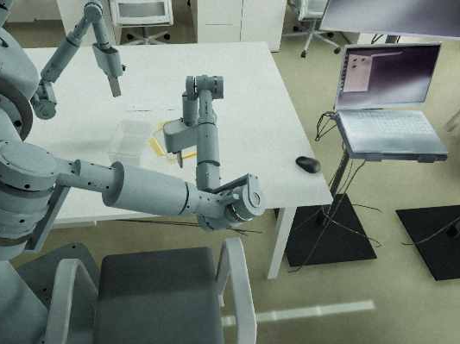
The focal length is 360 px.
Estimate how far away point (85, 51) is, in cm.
190.7
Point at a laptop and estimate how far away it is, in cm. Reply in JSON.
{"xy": [380, 81], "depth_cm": 130.7}
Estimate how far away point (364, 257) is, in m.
1.915
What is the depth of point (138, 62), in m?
1.848
